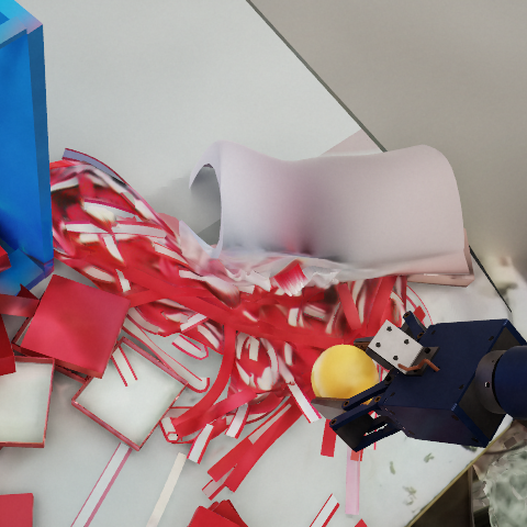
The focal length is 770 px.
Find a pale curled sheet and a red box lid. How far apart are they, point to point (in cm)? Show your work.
Pale curled sheet: pixel (421, 223), depth ~ 93.6 cm
Red box lid: pixel (80, 312), depth ~ 84.0 cm
Gap in the image plane ~ 39.7 cm
Depth gap = 93.6 - 84.0 = 9.6 cm
Straight-line distance = sqrt(gap in the image plane**2 + depth gap**2) = sqrt(39.7**2 + 9.6**2) = 40.8 cm
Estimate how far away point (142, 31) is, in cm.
107.1
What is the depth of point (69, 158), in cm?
93.9
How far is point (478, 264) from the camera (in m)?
1.057
